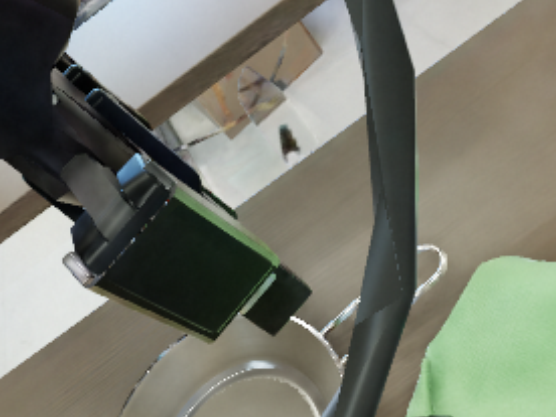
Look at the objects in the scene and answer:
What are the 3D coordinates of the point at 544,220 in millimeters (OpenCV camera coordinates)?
(125, 4, 355)

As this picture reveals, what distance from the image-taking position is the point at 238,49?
1.154 ft

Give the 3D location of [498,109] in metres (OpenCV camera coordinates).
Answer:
(0.123, -0.056, 0.410)

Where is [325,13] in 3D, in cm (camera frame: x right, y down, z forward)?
(12.6, -52.6, 190.4)

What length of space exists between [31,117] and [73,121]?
11 millimetres

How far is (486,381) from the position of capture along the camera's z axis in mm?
322

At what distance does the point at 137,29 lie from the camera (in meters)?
0.414

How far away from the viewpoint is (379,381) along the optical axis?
0.252 feet

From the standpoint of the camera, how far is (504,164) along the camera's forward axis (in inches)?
15.20

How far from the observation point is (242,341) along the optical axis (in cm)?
38.9

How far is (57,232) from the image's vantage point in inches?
75.58

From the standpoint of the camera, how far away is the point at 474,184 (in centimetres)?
38.9

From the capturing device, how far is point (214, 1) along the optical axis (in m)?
0.383
